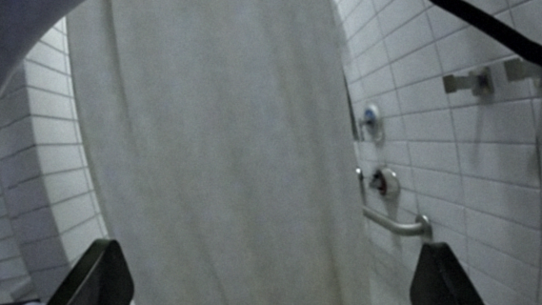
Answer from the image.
- in the cam frame, jaws up or down toward pixel x=23, y=2
- up
- in the cam frame, jaws up or down toward pixel x=14, y=30
- up
- How far forward along the tool axis does pixel x=23, y=2 sit relative to the gripper's fingertips?
- approx. 34 mm
- From the tips of the fingers, how far forward along the approach axis is pixel x=14, y=30?
- approx. 40 mm
- Where's pixel x=23, y=2 relative to the claw, left or right?
- left
